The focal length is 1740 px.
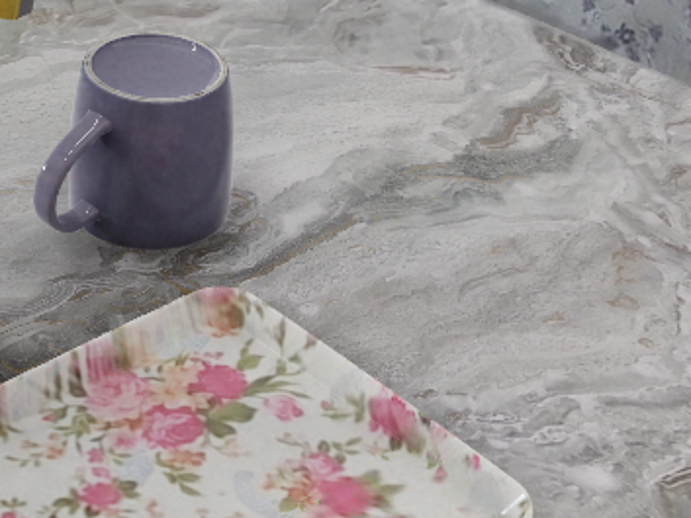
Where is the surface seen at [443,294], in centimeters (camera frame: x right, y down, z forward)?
(5.0, 1.8, 89.4)

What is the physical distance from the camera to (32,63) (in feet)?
3.416

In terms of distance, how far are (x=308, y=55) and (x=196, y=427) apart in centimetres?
36.4

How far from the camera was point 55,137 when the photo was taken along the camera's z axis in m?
0.977

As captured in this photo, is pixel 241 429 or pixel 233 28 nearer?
pixel 241 429

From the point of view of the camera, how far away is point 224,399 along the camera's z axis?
0.802 metres

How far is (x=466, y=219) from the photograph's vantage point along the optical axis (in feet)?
3.124

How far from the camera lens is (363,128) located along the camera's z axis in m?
1.020

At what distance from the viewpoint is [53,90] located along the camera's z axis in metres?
1.018

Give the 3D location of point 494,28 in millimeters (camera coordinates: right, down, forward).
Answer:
(97, -151, 1139)

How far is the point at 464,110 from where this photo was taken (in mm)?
1048

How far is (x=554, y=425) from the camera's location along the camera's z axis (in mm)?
819

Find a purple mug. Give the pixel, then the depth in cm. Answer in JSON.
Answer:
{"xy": [139, 196], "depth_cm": 87.5}

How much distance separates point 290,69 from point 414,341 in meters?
0.269

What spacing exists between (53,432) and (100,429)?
0.021 meters

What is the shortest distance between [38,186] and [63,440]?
0.487ft

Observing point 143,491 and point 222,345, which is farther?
point 222,345

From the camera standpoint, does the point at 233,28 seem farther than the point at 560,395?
Yes
